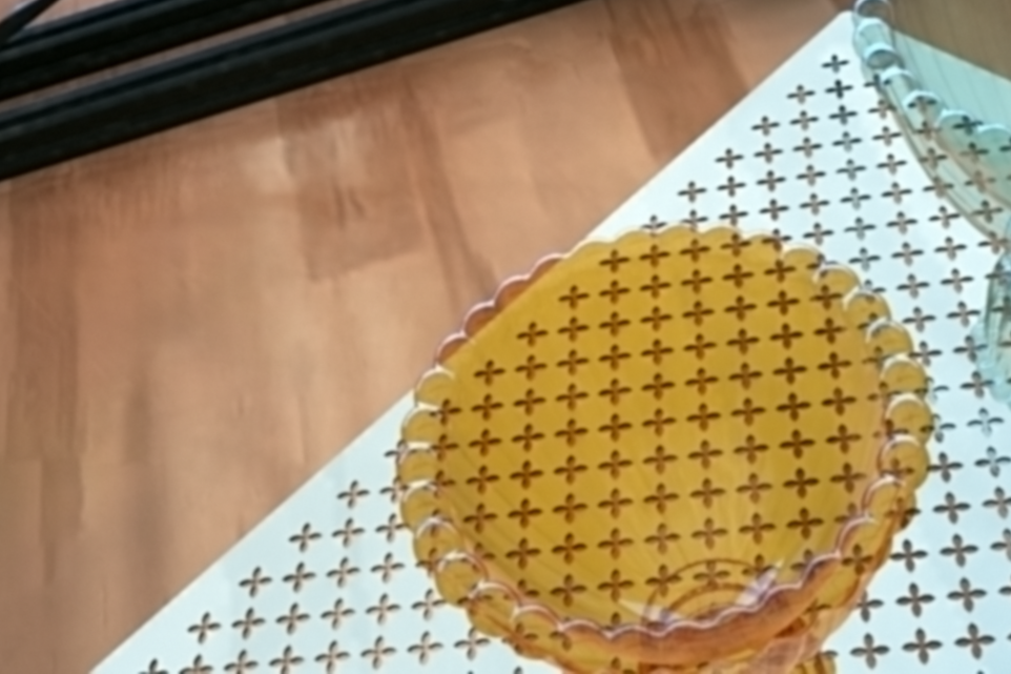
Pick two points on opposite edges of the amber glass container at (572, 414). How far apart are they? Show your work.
True size: about 6.8 cm
Edges: (403, 447), (926, 447)
Size in the image = 926 - 403 = 523 px
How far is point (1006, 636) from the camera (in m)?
0.274
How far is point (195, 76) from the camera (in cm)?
62.1
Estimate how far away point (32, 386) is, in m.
0.553
